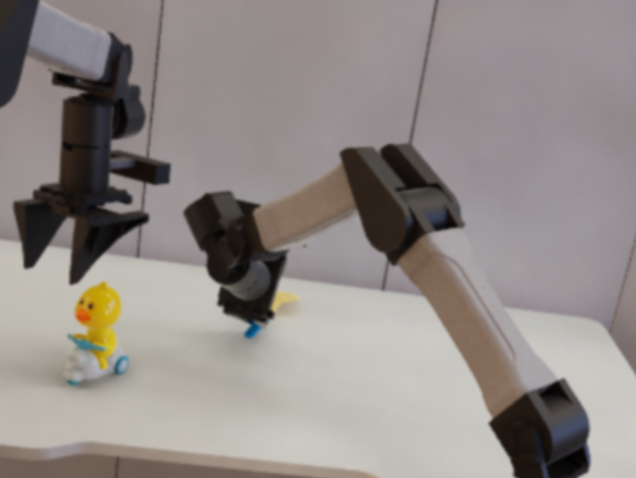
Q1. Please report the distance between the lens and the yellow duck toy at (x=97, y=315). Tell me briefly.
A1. It's 1.28 metres away.

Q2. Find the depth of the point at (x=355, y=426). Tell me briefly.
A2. 1.30 metres from the camera.

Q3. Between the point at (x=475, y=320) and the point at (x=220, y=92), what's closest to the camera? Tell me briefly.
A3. The point at (x=475, y=320) is closer to the camera.

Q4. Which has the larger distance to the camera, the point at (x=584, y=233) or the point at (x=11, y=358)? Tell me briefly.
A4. The point at (x=584, y=233) sits farther back.

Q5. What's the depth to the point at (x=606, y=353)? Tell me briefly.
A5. Around 1.64 metres.

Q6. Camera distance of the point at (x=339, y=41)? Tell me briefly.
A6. I'd say 1.61 metres.

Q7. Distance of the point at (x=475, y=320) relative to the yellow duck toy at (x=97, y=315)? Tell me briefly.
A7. Close to 0.48 metres.

